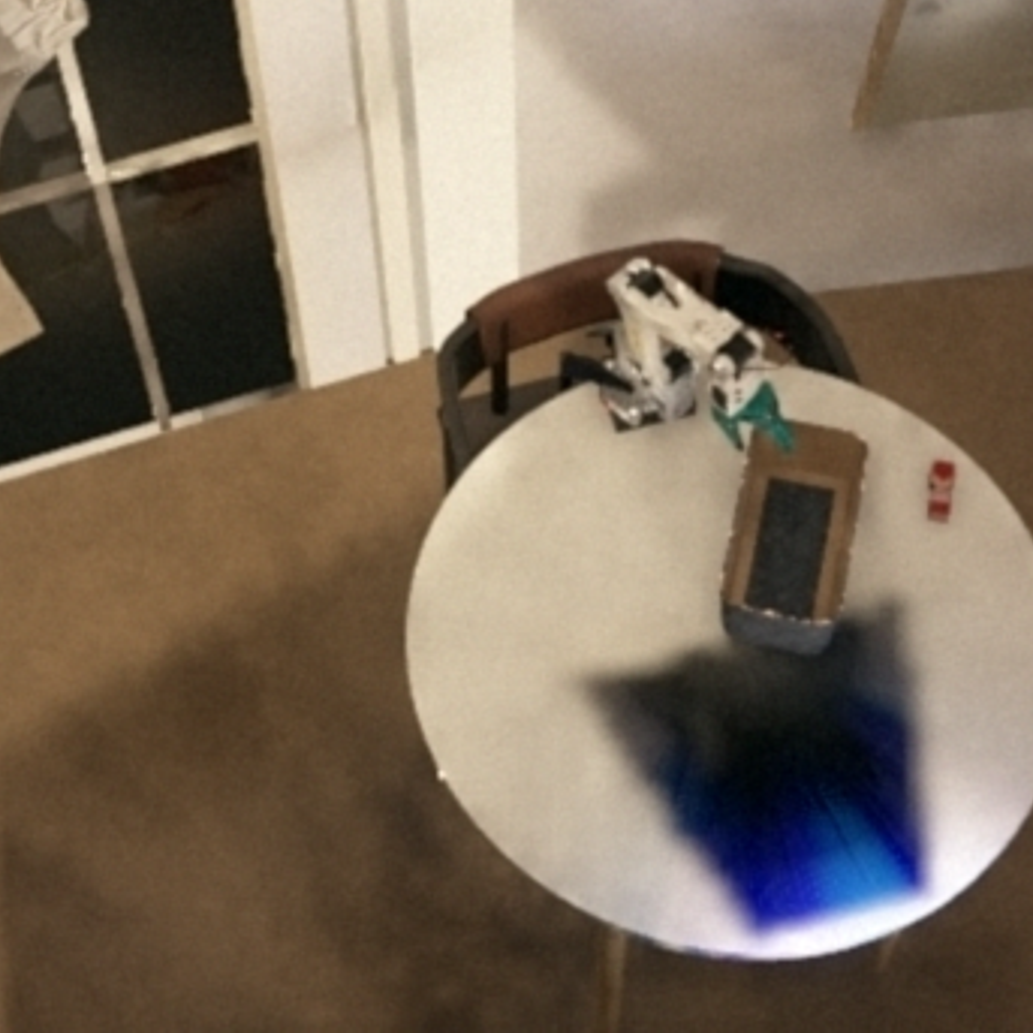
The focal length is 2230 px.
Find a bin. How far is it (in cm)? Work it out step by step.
Position in the image: (787, 510)
Edge pixels: (770, 646), (814, 424)
Apparent span = √((814 - 770)² + (646 - 424)²) = 226 px
True span ≈ 26.4 cm
Depth = focal length × true span / apparent span = 2230 × 26.4 / 226 = 260.5 cm
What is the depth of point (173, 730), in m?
3.285
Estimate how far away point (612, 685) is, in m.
2.484
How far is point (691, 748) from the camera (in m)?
2.436
